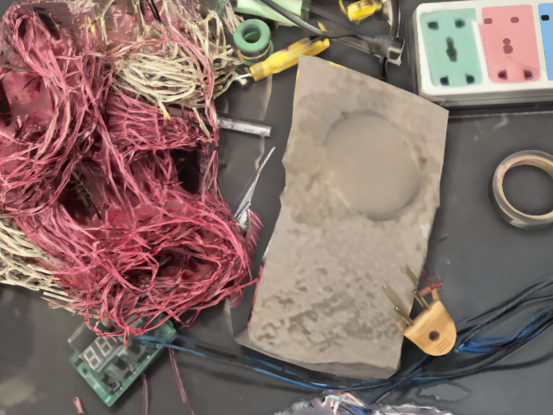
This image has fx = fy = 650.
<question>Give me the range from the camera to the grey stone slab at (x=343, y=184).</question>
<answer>52.4 cm</answer>
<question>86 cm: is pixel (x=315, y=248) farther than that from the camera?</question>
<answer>no</answer>
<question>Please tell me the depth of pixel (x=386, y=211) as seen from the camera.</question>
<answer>51.6 cm</answer>
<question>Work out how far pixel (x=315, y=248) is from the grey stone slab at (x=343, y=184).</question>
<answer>5.6 cm</answer>
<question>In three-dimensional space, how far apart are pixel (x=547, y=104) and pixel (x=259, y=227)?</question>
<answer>25.8 cm</answer>
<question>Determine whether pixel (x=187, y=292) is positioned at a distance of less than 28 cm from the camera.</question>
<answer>no</answer>
